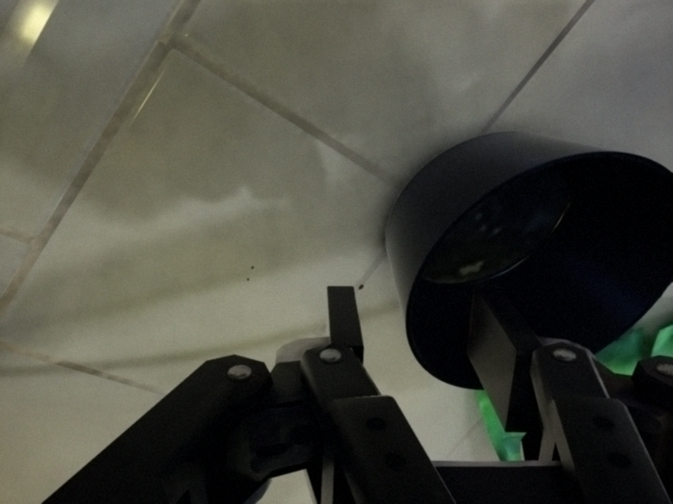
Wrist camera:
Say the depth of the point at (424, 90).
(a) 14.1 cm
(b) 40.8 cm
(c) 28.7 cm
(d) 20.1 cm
(d) 20.1 cm
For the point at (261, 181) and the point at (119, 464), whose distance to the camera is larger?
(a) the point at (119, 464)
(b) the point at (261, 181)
(b) the point at (261, 181)
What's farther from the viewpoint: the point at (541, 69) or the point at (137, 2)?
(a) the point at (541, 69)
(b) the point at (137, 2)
(a) the point at (541, 69)
